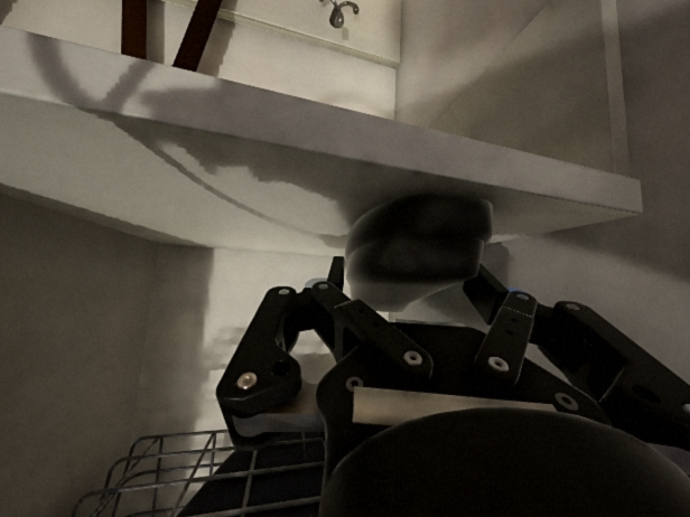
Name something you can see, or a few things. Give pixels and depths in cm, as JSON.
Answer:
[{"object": "dark cloth", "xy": [262, 492], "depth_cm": 20.9}, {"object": "black shoe", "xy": [390, 255], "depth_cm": 12.4}, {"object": "dark brown strap", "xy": [205, 20], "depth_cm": 33.3}]

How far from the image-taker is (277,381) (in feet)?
0.231

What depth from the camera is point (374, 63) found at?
44.6 cm

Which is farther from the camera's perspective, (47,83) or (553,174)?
(553,174)

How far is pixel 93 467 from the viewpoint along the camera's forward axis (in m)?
0.242

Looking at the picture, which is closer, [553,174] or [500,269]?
[553,174]

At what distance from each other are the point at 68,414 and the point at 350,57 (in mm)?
602

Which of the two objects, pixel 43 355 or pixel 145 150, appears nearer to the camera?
pixel 145 150

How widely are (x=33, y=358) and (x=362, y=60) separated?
57.2cm

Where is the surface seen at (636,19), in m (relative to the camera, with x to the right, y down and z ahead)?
(0.158, -0.129, 0.128)

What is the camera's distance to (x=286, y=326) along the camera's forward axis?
11.6 cm

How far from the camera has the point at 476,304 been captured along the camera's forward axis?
14.2cm

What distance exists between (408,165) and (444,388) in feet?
0.251

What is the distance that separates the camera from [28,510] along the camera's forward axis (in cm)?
18.0

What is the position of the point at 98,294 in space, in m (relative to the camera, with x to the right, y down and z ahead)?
(-0.237, 0.035, 0.231)

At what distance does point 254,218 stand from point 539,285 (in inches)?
8.18

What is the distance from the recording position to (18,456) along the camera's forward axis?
0.170 metres

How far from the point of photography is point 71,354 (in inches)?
8.12
